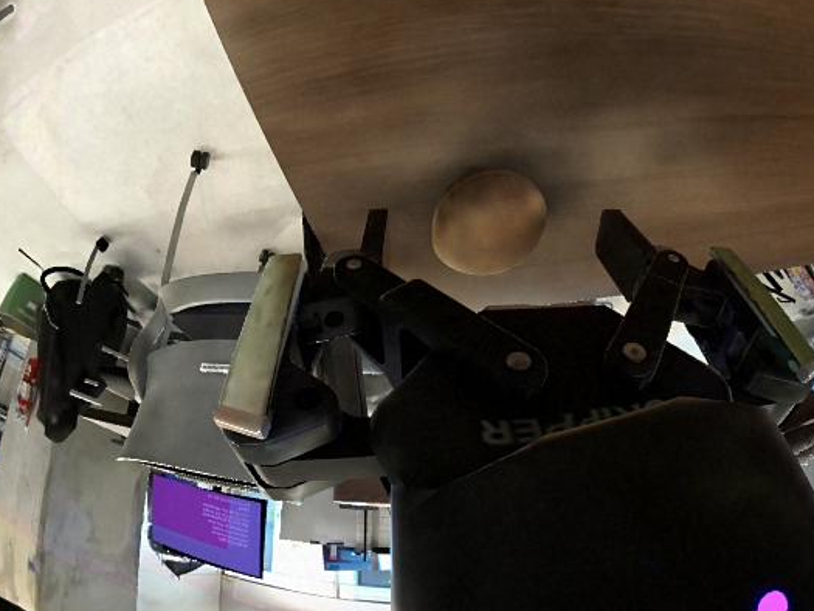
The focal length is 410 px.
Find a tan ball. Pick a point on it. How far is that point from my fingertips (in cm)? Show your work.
Where the fingertips would meet: at (494, 214), depth ≈ 17.0 cm
Tan ball: at (493, 220), depth ≈ 15.8 cm
Forward = object depth - fingertip depth = 15.8 - 17.0 = -1.2 cm
Right of the fingertips ≈ -0.2 cm
Down from the fingertips ≈ 0.4 cm
Total distance = √(forward² + right² + down²) = √((-1.2)² + (-0.2)² + 0.4²) = 1.3 cm
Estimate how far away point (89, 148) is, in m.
0.946
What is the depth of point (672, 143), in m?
0.161
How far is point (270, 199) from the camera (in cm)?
117.4
